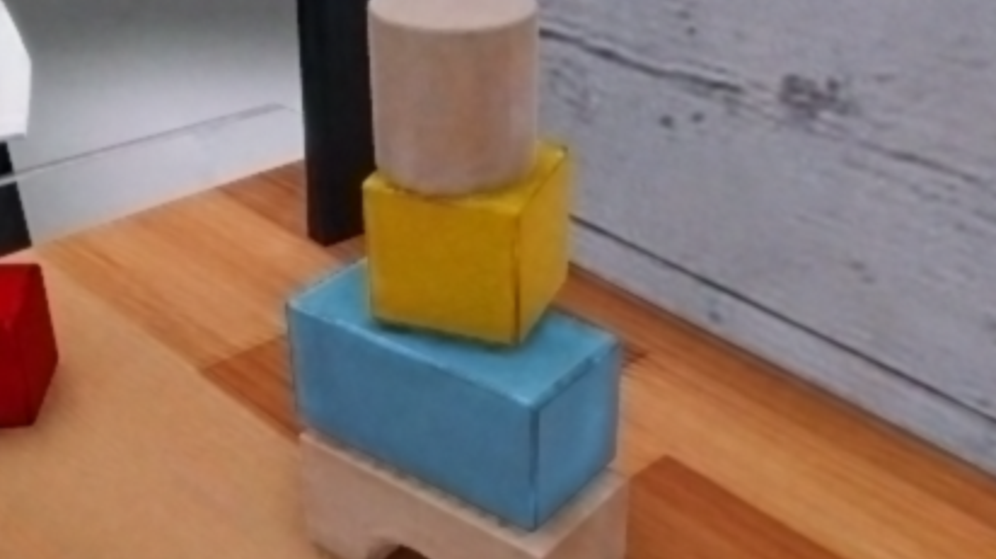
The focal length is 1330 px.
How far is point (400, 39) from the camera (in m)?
0.217
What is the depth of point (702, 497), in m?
0.302
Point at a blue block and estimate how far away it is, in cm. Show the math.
Pixel: (426, 419)
Endpoints: (287, 323), (616, 449)
Apparent span = √((616 - 287)² + (449 - 323)²) = 352 px
Actual span ≈ 6.8 cm
Depth = focal length × actual span / apparent span = 1330 × 6.8 / 352 = 25.7 cm
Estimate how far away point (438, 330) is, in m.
0.245
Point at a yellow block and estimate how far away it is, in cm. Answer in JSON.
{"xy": [506, 277], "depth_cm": 23.5}
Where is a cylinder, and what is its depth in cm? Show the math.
Pixel: (441, 105)
Endpoints: (372, 87), (536, 87)
Apparent span = 536 - 372 = 164 px
Actual span ≈ 2.8 cm
Depth = focal length × actual span / apparent span = 1330 × 2.8 / 164 = 22.7 cm
